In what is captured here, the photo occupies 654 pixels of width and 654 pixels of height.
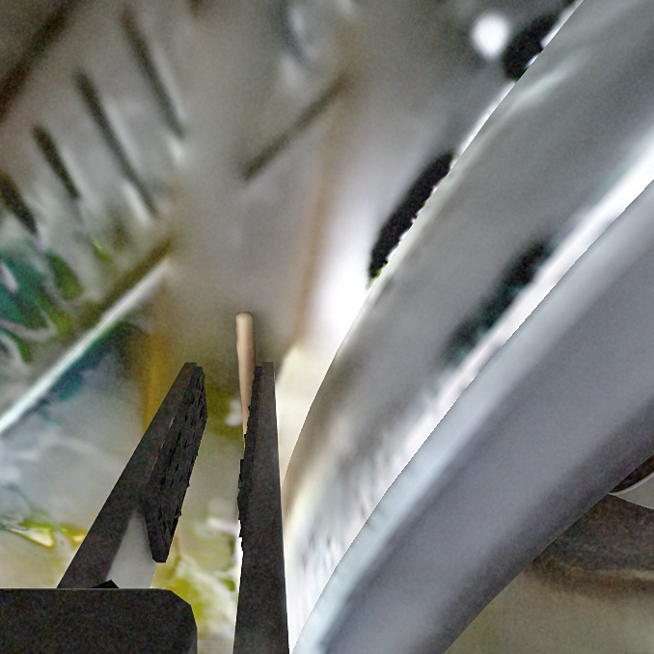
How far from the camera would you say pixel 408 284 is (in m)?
0.098

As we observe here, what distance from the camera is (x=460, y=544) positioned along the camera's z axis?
0.259 feet

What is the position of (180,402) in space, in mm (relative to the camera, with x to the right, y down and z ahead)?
(-43, 22, 97)

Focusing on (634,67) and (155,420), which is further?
(155,420)

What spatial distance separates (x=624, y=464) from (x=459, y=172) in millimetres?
73

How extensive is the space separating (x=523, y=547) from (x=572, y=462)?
0.080ft

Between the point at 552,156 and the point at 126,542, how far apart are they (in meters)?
0.110

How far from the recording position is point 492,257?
76 millimetres

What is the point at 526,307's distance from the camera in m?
0.065

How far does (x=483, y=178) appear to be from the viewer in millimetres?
89

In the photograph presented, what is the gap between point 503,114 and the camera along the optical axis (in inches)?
3.67

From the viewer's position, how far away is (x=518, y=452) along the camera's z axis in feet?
0.226

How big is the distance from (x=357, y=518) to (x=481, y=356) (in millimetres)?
49

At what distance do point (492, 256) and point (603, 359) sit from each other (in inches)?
1.03

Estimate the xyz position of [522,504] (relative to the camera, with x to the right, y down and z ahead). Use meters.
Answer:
(0.036, 0.034, 0.075)

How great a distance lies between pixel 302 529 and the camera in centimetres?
11.6

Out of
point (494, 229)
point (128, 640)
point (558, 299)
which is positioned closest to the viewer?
point (128, 640)

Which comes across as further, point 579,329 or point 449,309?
point 449,309

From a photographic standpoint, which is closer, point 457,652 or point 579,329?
point 579,329

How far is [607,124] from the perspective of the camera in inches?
2.64

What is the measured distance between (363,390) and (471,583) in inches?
1.88

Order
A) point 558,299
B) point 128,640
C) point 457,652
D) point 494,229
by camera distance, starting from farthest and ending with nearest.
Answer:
point 457,652
point 494,229
point 558,299
point 128,640

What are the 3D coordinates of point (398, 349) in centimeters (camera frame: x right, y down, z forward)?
(1.6, 0.5, 9.2)
